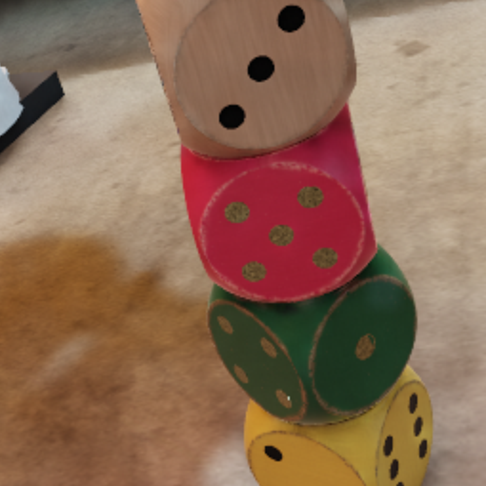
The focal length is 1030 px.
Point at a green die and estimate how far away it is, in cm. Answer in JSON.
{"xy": [281, 347], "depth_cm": 30.8}
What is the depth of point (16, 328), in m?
0.532
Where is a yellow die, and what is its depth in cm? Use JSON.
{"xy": [288, 467], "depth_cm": 34.7}
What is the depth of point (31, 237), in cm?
61.2
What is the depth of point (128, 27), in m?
0.877
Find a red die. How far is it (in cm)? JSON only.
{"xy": [244, 220], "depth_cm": 29.0}
